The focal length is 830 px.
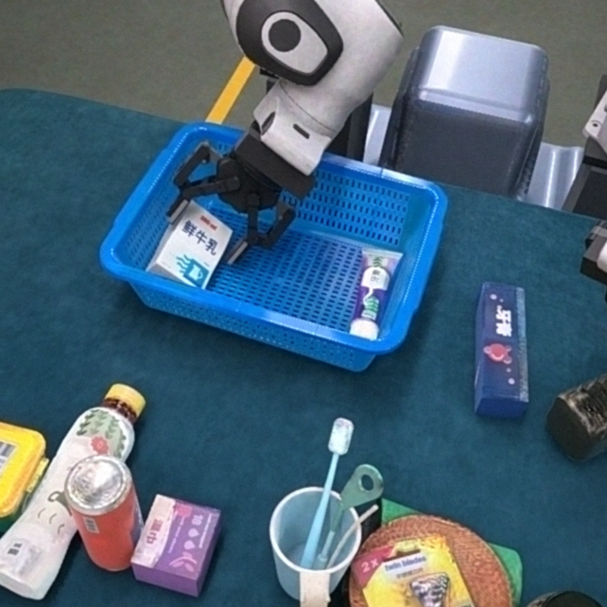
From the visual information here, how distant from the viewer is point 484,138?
1.255 m

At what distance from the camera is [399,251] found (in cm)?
105.3

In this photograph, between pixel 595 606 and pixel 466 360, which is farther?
pixel 466 360

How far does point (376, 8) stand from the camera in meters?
0.835

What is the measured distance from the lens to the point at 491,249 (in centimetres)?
107.8

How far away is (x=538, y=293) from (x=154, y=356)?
0.480m

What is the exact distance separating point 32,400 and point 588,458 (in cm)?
60.5

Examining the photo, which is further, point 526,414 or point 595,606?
point 526,414

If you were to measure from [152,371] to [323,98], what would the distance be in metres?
0.356

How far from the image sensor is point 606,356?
0.982 meters

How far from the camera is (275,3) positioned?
0.799 m

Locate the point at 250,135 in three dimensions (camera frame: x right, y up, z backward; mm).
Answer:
(-55, 173, -853)

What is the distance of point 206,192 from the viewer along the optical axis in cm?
94.6

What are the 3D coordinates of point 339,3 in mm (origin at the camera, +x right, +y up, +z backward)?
(37, 301, -830)

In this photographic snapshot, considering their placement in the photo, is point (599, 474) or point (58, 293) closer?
point (599, 474)

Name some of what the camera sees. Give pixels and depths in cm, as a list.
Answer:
- white bottle (35,569): 73.9 cm
- blue basket (406,278): 96.8 cm
- red can (112,508): 68.7 cm
- round brown disc (493,598): 76.8 cm

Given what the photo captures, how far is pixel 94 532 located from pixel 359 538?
0.230 meters

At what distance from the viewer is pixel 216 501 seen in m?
0.845
